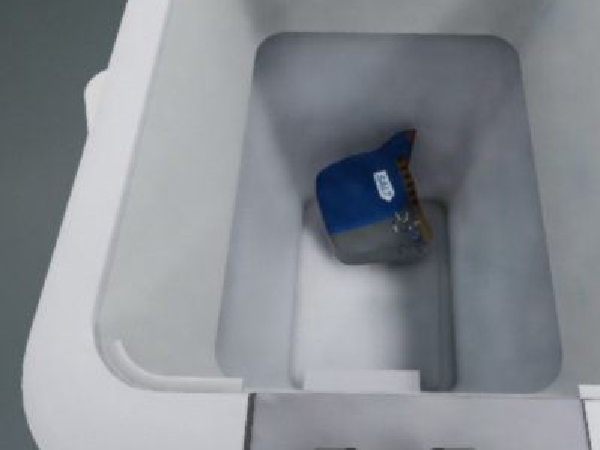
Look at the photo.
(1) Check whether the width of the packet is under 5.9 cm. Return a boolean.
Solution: false
